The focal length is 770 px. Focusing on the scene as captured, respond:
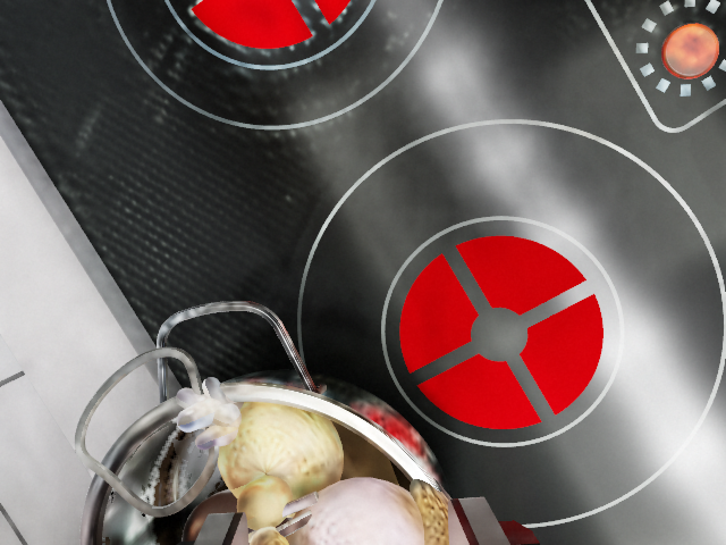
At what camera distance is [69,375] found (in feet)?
0.75

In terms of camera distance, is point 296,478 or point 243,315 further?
point 243,315

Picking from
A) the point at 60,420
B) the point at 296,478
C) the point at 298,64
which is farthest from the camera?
the point at 60,420

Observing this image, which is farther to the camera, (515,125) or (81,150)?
(81,150)

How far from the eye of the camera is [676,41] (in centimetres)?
17.4

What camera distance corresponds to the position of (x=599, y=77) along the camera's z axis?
0.593ft

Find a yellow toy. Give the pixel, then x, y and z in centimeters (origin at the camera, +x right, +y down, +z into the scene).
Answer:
(263, 455), at (-2.2, 4.1, 17.2)

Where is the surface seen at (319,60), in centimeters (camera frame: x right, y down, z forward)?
(-1.1, -5.3, 19.3)

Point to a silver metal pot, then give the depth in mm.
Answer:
(414, 464), 171 mm

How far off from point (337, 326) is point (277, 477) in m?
0.05

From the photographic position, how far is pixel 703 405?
19.0cm

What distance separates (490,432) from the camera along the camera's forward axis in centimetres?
20.2

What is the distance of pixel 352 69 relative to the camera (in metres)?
0.19

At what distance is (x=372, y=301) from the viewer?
20.2 centimetres

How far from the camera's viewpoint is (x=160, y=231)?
0.687 ft

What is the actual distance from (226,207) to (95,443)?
8.5cm

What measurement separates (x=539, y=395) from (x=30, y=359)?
0.15 m

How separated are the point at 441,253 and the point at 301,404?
53 mm

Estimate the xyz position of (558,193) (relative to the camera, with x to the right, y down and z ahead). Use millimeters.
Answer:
(47, -19, 187)
